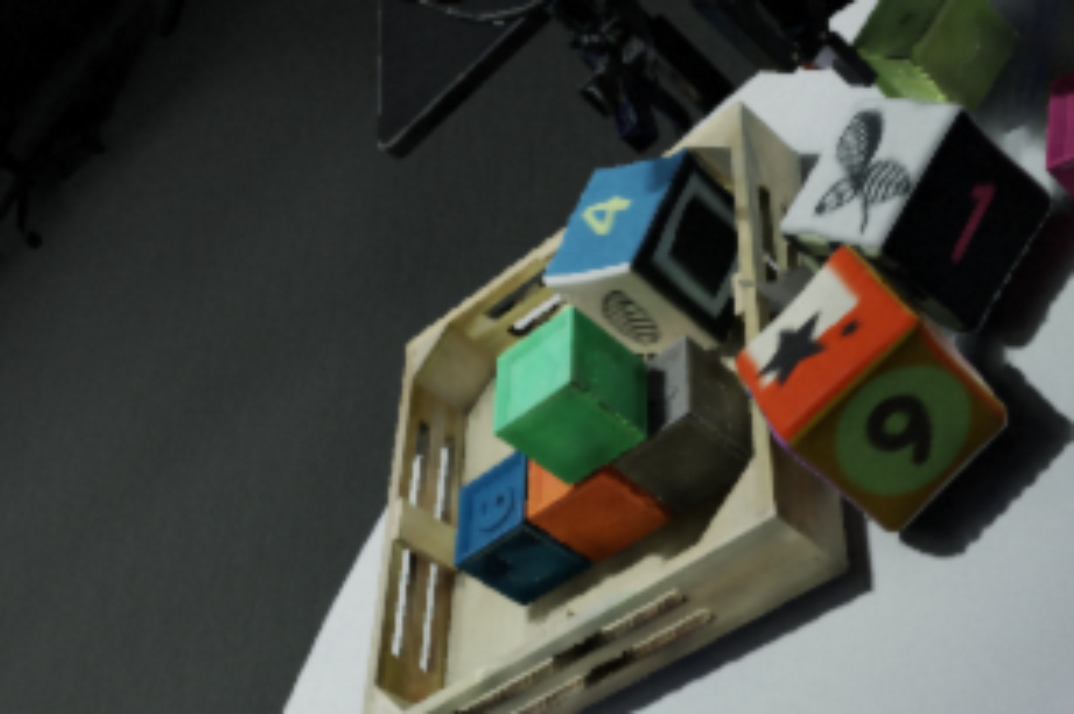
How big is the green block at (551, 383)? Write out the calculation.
Real size: about 8.3 cm
Endpoints: (508, 350), (633, 446)
Size in pixels = sqrt((633 - 508)^2 + (446 - 350)^2) = 158 px
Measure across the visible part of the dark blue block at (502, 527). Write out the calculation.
Real size: about 7.4 cm
Endpoints: (474, 479), (542, 596)
Size in pixels = sqrt((542 - 474)^2 + (596 - 479)^2) = 135 px
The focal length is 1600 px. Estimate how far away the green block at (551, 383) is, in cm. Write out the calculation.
Depth = focal length * real size / size in pixels = 1600 * 8.3 / 158 = 84.1 cm
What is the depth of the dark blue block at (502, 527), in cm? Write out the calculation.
Depth = focal length * real size / size in pixels = 1600 * 7.4 / 135 = 87.7 cm
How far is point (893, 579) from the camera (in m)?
0.700
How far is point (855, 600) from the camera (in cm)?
71.0
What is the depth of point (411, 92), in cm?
125.9
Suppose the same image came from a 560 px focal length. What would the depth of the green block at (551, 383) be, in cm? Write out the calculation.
Depth = focal length * real size / size in pixels = 560 * 8.3 / 158 = 29.4 cm
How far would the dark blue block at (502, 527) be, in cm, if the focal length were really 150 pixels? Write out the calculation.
Depth = focal length * real size / size in pixels = 150 * 7.4 / 135 = 8.2 cm
